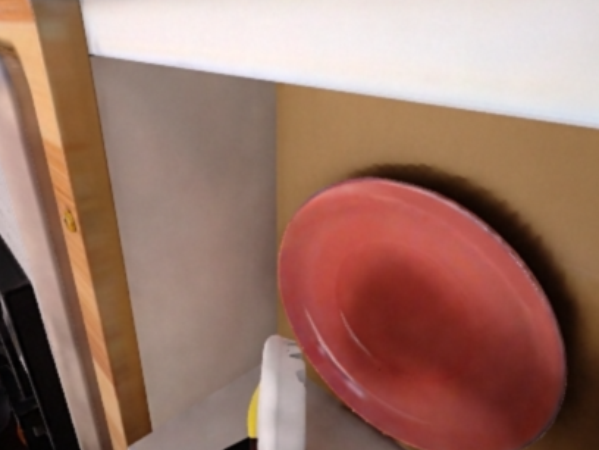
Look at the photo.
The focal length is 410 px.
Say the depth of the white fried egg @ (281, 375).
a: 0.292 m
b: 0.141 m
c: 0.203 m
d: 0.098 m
d: 0.098 m
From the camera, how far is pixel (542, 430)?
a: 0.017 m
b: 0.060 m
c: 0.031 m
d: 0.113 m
d: 0.113 m
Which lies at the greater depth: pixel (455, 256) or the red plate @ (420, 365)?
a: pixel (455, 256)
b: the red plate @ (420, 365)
b: the red plate @ (420, 365)
